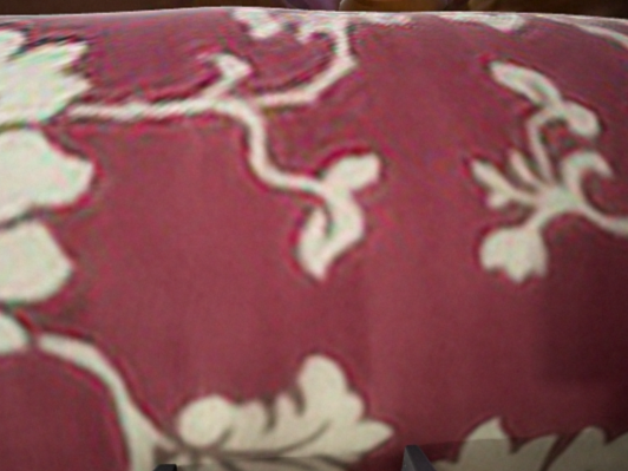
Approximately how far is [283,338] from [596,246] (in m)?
0.088

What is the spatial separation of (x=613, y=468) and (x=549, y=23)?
15.8 cm

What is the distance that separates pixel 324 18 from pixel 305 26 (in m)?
0.014

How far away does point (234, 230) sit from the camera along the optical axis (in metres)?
0.095

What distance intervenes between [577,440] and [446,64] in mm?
122

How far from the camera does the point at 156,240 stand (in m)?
0.093

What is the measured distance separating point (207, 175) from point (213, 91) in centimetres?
2.6

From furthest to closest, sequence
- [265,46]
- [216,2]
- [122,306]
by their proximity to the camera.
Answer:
[216,2] > [265,46] > [122,306]

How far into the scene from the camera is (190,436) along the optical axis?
9.6 centimetres

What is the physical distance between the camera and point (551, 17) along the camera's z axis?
155 millimetres

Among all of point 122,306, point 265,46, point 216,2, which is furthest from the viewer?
point 216,2

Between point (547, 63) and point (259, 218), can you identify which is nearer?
point (259, 218)

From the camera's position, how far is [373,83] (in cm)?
11.4

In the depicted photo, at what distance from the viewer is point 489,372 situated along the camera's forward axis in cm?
10.5

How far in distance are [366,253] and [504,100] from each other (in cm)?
6.4

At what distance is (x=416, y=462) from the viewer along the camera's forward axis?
0.101 meters

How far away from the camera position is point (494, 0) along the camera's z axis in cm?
31.7

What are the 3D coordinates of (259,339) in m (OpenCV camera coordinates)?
(-0.014, 0.026, 0.094)

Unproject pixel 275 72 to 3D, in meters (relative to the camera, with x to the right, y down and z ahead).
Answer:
(-0.011, -0.048, 0.112)

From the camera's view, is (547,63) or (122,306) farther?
(547,63)

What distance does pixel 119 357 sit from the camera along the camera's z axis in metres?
0.091

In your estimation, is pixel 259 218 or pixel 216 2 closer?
pixel 259 218

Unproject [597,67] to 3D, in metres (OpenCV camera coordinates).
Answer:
(0.091, -0.054, 0.126)
